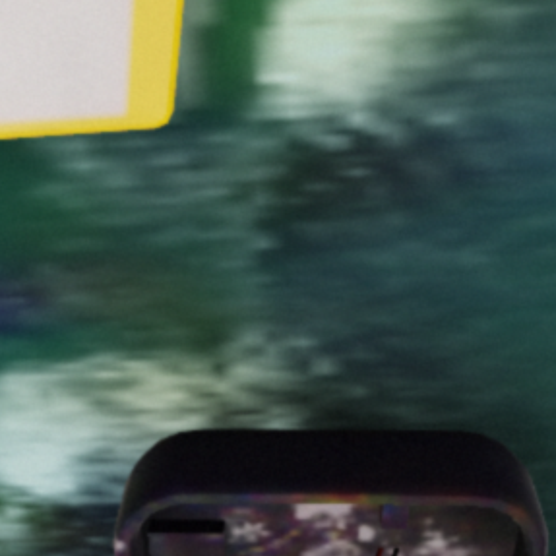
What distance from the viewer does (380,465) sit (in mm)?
98

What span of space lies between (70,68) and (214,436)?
46 millimetres

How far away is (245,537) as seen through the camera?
0.104 meters

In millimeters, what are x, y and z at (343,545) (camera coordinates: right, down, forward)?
(8, 33, 104)

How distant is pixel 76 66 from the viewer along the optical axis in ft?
0.252

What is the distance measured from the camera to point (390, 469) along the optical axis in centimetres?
9.7

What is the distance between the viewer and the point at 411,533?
0.103 meters

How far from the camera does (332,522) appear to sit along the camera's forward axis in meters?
0.102

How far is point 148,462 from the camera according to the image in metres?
0.102

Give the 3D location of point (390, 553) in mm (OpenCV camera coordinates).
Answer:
(14, 34, 105)

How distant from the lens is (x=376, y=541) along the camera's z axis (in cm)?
10.4

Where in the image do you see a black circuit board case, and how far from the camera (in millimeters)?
(349, 553), 105 millimeters

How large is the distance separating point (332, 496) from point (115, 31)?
52 millimetres
